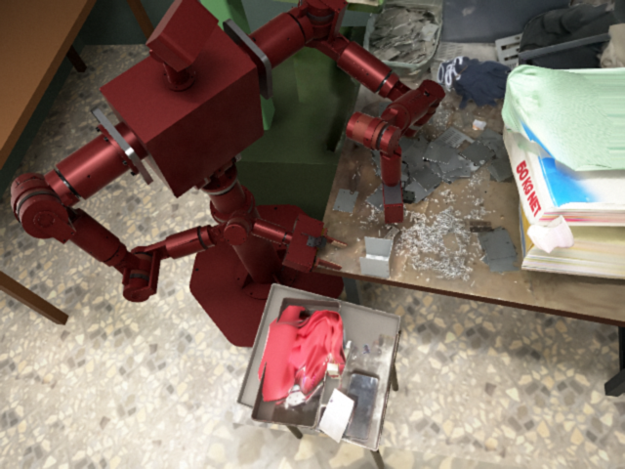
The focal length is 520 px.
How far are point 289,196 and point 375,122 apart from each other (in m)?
1.198

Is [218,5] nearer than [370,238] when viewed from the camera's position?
No

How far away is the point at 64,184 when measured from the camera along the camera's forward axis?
105.1 cm

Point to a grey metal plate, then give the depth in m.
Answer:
(342, 200), 1.513 m

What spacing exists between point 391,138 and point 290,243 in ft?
1.467

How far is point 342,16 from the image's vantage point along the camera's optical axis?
1203 mm

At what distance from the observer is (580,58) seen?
1.444 m

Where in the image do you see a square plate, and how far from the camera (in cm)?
(476, 149), 152.3 cm

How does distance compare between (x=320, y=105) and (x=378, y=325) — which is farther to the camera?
(x=320, y=105)

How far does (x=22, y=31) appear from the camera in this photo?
221.3 cm

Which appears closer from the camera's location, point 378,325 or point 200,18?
point 200,18

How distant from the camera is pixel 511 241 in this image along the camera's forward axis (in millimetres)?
1358

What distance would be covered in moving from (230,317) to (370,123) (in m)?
1.141

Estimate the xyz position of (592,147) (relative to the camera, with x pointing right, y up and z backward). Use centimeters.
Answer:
(53.6, 16.8, -98.8)

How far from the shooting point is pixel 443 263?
4.459ft

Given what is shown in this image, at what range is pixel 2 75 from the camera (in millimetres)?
2079

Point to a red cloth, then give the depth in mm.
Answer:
(289,345), 1375 mm

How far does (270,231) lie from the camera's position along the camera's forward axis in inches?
53.50

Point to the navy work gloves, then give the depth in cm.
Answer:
(490,75), 158.3 cm

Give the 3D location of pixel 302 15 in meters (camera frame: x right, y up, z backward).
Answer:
(-0.024, 0.503, -1.182)

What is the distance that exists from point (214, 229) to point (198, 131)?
0.295m
